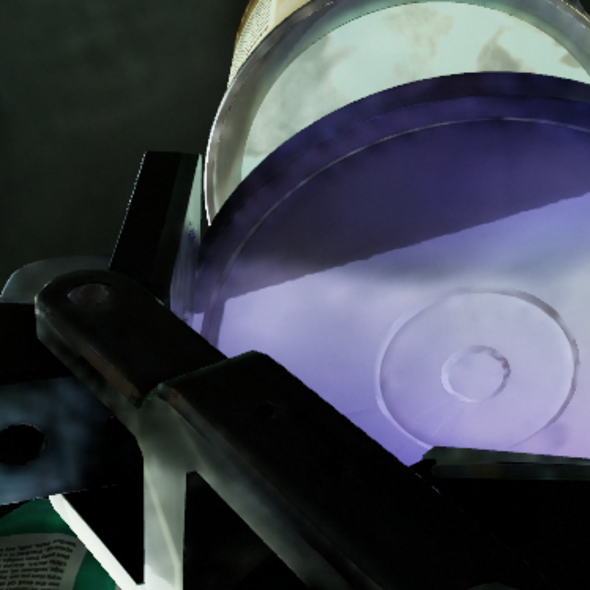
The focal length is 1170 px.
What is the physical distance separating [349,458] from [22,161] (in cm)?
21.5

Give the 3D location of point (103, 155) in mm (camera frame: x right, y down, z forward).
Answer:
(-47, -34, 288)

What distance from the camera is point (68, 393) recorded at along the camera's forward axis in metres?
0.117

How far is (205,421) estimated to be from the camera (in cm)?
9.5

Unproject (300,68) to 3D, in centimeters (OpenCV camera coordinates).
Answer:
(0.1, -4.1, 21.4)

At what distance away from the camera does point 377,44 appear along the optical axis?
21.1 centimetres

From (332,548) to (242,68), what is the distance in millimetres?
141

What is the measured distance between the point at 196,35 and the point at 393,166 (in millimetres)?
132

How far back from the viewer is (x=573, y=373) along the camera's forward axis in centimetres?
16.9

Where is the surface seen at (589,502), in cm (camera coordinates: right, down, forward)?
(2.5, 1.8, 10.0)

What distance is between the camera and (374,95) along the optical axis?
152mm

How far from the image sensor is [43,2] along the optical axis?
0.269 m

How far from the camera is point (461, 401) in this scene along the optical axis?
172 mm

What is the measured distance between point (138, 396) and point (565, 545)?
0.128 feet

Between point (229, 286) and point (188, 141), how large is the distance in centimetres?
12.9

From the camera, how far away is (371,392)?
0.171m

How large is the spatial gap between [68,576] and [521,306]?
192 millimetres

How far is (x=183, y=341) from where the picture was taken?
0.112m
